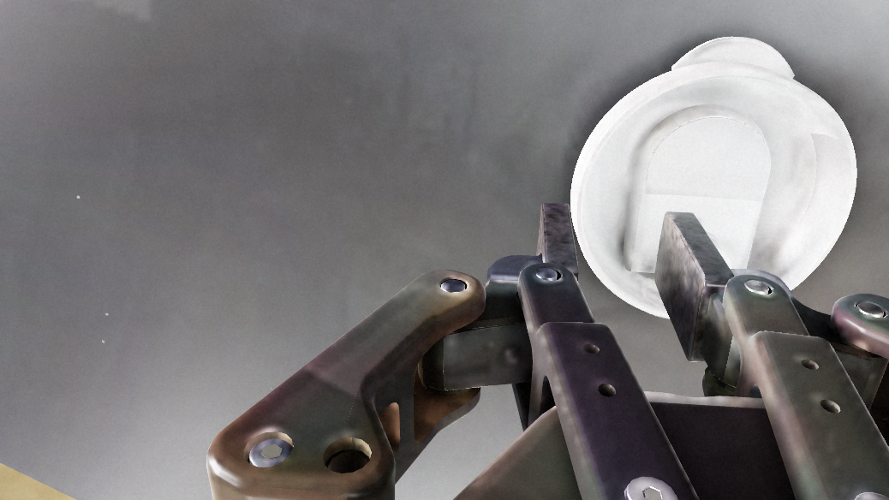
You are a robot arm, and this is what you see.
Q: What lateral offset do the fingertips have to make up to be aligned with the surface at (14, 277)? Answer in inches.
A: left: 8.5in
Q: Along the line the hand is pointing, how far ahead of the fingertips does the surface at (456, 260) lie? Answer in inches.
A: about 2.1in
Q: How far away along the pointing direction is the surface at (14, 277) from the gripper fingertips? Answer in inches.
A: about 2.1in
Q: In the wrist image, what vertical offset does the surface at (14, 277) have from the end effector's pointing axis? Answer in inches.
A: down: 1.8in
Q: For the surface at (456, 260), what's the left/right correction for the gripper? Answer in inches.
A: left: 1.8in
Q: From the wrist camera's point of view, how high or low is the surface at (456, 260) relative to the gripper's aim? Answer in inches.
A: down: 1.4in
